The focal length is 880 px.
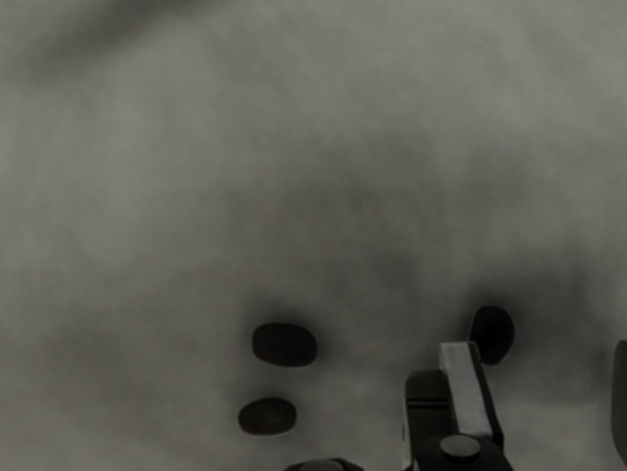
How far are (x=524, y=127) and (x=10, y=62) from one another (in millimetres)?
95

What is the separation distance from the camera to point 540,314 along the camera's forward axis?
0.171 meters

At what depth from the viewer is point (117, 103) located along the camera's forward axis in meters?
0.163

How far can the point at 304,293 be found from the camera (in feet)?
0.565

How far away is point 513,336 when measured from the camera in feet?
0.553

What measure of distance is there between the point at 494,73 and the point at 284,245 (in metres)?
0.051

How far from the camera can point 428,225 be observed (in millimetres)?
167

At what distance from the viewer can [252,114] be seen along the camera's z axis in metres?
0.163

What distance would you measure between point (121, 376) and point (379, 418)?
5.1 centimetres

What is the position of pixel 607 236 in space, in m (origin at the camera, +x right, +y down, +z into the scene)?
(0.056, 0.000, 0.166)

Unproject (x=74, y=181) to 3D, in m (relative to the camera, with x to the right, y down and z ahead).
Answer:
(-0.044, -0.010, 0.168)

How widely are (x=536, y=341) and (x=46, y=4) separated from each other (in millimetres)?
111

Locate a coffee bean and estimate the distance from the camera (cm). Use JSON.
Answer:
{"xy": [485, 324], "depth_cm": 16.7}

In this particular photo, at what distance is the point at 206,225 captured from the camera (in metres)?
0.169

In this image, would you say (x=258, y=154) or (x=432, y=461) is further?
(x=258, y=154)

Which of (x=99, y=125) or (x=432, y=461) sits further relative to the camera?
(x=99, y=125)

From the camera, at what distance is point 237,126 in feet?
0.536
